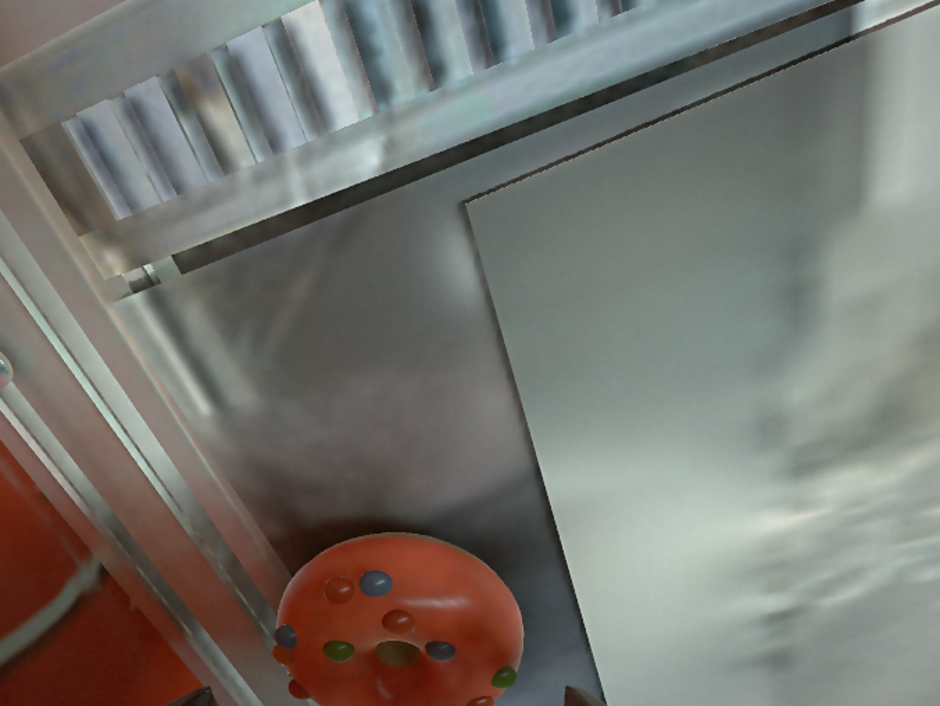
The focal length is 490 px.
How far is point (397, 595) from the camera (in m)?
0.12
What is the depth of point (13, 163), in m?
0.10
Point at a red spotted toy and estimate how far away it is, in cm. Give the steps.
Pixel: (374, 635)
Edges: (274, 632), (523, 637)
Span in the image = √((523 - 274)² + (637 - 632)²) = 249 px
Actual span ≈ 6.4 cm
Distance from the camera = focal length × actual span / span in the image = 490 × 6.4 / 249 = 12.6 cm
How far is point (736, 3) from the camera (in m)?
0.08
